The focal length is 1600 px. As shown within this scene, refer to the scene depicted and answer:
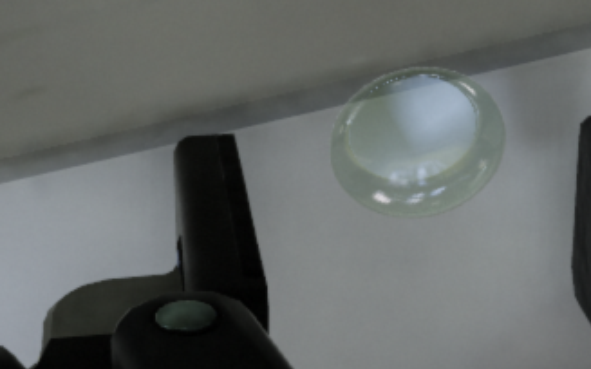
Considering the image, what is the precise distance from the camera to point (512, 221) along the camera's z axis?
7.46 inches

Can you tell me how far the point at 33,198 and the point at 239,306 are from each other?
0.193ft

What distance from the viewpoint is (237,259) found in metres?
0.139

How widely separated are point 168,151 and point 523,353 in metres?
0.055

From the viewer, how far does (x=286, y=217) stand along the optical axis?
0.185 meters

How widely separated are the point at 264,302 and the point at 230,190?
2.0cm

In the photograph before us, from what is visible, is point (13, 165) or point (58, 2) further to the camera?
point (58, 2)

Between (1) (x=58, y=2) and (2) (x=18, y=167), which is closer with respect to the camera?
(2) (x=18, y=167)

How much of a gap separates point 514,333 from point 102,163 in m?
0.057

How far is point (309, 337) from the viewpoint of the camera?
0.647ft

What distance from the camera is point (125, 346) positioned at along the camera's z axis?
0.401 ft

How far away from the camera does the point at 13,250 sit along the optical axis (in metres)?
0.184

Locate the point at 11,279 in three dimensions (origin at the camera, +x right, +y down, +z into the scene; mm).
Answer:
(-33, 11, 187)

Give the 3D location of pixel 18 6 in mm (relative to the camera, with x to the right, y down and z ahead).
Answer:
(-35, -23, 201)

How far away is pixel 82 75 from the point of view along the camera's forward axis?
0.608 ft

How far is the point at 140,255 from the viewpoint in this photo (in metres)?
0.187
